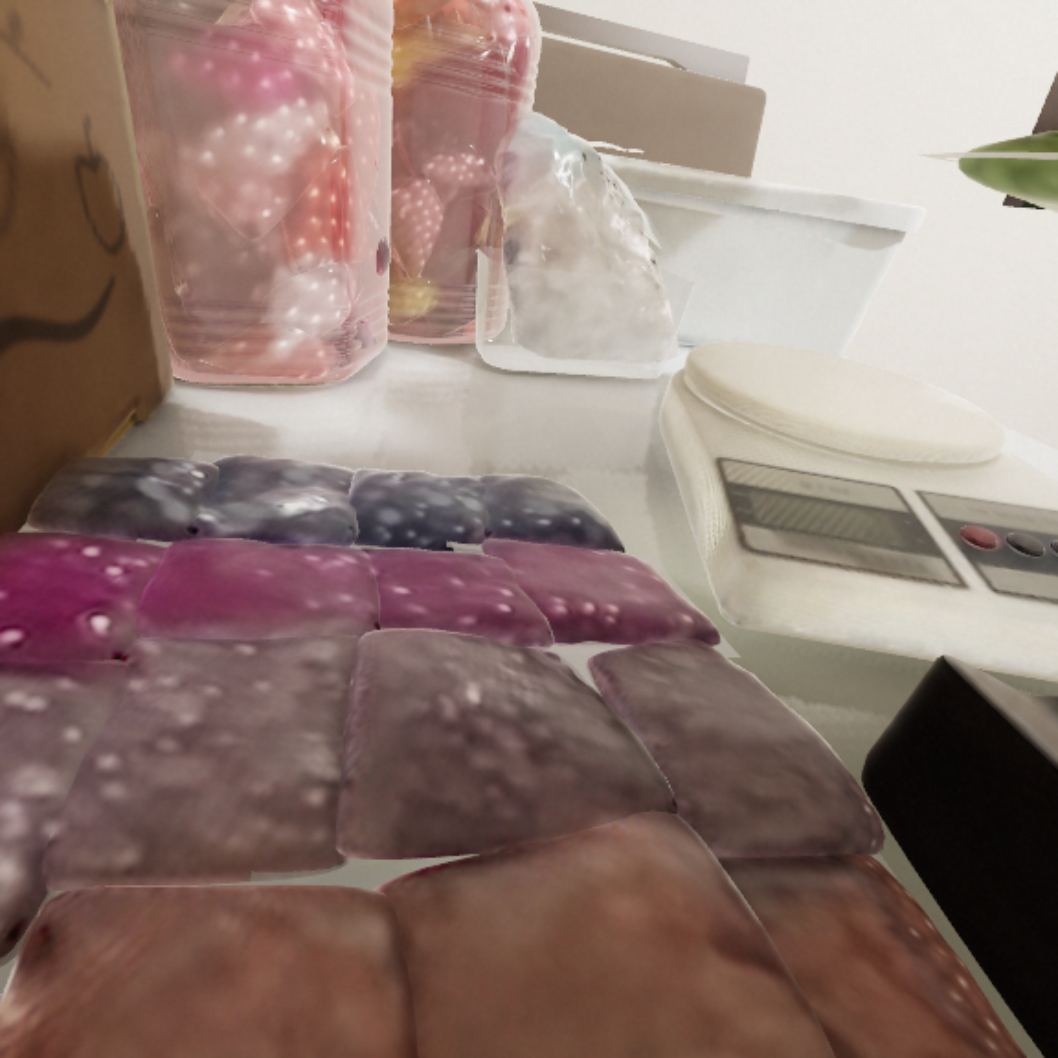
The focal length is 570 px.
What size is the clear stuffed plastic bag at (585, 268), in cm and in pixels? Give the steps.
True size ≈ 14.2 cm
Edge pixels: (560, 372), (611, 169)
Size in the image = √((611 - 560)² + (372 - 169)²) = 209 px
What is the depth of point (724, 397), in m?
0.248
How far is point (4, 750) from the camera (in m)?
0.091
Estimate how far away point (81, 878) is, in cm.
8.3
